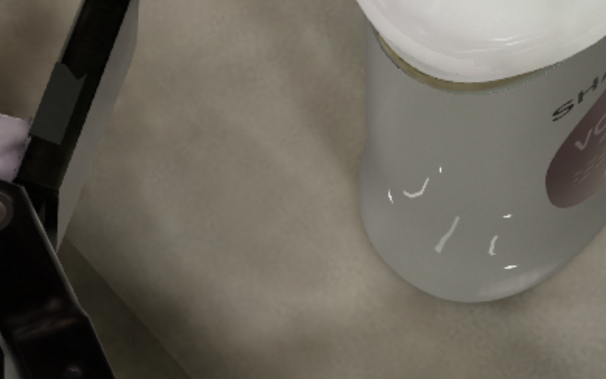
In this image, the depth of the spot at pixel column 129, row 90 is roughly 75.5 centimetres.
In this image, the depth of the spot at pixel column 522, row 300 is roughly 74.4 centimetres.
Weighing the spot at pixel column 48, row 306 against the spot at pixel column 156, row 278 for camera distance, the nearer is the spot at pixel column 48, row 306.
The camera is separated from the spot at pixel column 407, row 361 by 74.3 centimetres.
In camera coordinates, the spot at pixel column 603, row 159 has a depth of 66.7 centimetres.
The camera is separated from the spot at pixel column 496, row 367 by 74.2 centimetres.
